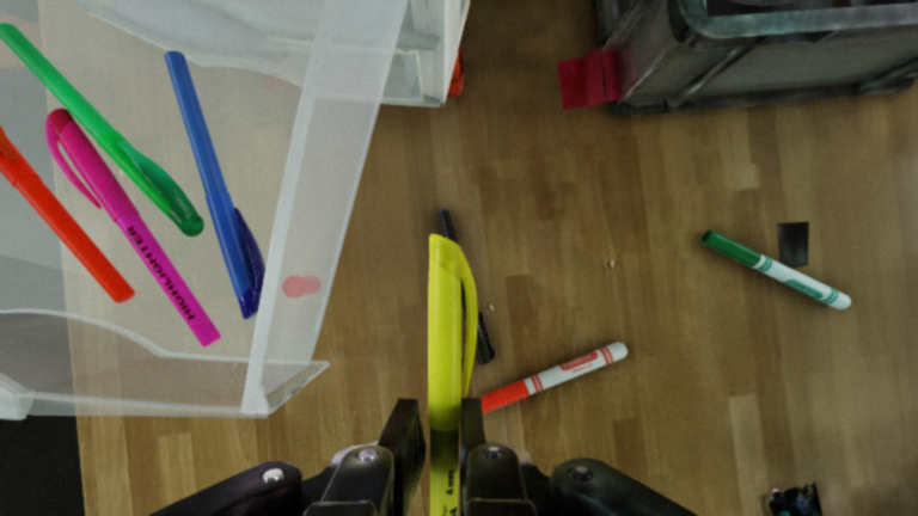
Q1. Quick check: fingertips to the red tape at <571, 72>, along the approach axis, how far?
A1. Approx. 22.1cm.

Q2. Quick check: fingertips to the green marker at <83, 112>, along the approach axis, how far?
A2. Approx. 5.6cm.

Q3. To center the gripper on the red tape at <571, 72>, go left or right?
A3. Right.

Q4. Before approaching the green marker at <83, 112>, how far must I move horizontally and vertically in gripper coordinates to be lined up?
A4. 17.6cm to the left; 12.9cm up.

